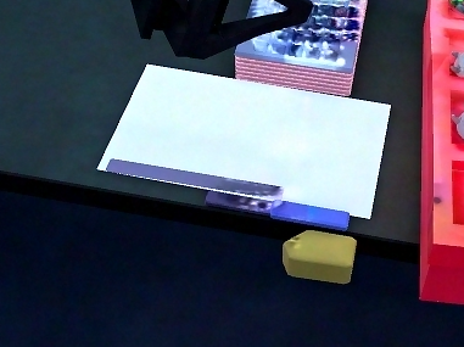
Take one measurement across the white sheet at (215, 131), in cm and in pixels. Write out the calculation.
Actual size ≈ 25.4 cm
Edges: (123, 115), (379, 161)
Size in pixels = √((379 - 123)² + (161 - 115)²) = 260 px
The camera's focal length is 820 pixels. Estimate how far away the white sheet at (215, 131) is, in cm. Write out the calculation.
Depth = focal length · actual size / size in pixels = 820 · 25.4 / 260 = 80.1 cm
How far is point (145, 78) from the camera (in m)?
0.83
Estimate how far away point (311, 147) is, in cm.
78.5
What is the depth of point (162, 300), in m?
1.57
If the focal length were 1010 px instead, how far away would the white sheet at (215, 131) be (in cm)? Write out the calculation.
Depth = focal length · actual size / size in pixels = 1010 · 25.4 / 260 = 98.7 cm
